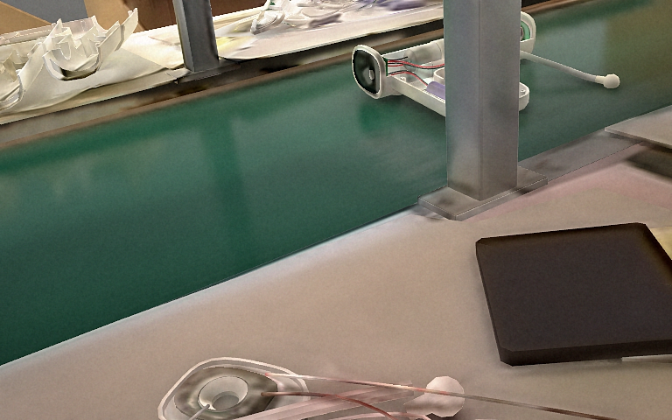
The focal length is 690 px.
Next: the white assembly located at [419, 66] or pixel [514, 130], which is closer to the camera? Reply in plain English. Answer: Pixel [514, 130], it seems.
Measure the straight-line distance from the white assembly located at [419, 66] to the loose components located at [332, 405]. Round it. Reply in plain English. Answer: Roughly 51 cm.
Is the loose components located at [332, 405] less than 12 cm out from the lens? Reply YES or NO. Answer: NO
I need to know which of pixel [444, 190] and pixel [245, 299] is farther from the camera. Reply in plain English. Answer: My answer is pixel [444, 190].
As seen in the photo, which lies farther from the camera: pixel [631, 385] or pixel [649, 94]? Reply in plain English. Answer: Looks like pixel [649, 94].
